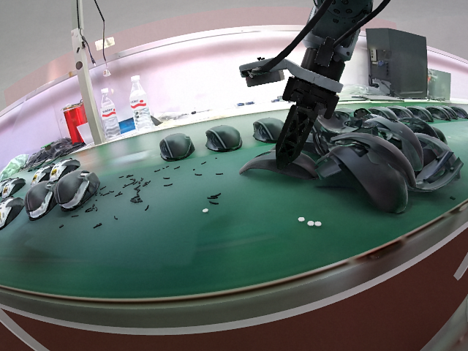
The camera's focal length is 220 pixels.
Question: Can you estimate how wide the dark computer mouse at (174, 147) actually is (centimeters)?
Answer: roughly 6.8cm

Question: Of the clear water bottle at (144, 118) and the dark computer mouse at (174, 147), which has the smaller depth?
Answer: the dark computer mouse

Question: the depth at the dark grey computer case at (410, 58) (centimeters)?
Answer: roughly 83.9cm

